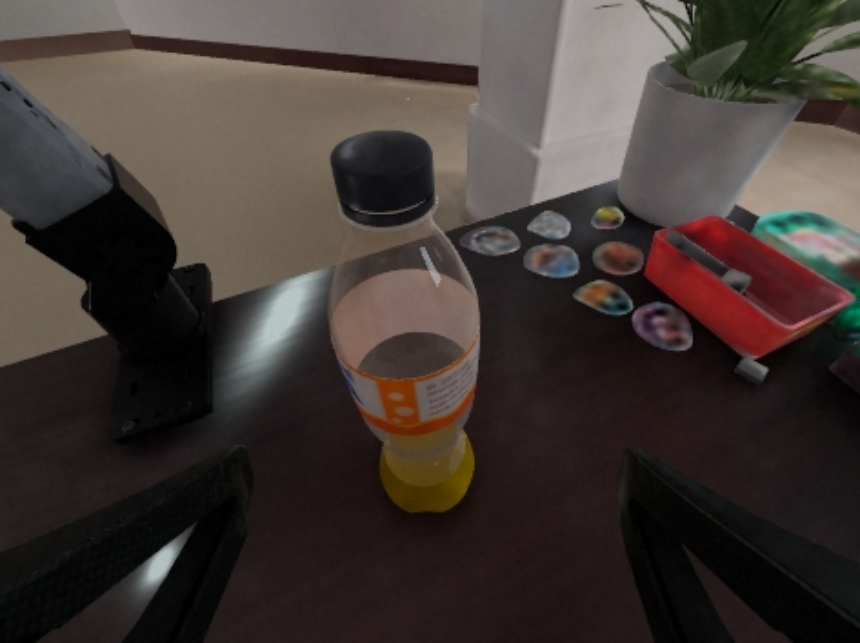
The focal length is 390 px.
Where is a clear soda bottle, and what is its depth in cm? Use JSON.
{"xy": [428, 307], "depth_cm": 12.6}
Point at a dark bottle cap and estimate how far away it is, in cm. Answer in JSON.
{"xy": [371, 160], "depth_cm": 10.2}
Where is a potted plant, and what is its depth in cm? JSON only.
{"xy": [691, 129], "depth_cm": 39.5}
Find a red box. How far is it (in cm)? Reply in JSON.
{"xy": [788, 316], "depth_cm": 37.5}
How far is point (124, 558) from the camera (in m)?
0.063
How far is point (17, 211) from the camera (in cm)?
22.8
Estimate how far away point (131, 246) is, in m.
0.264
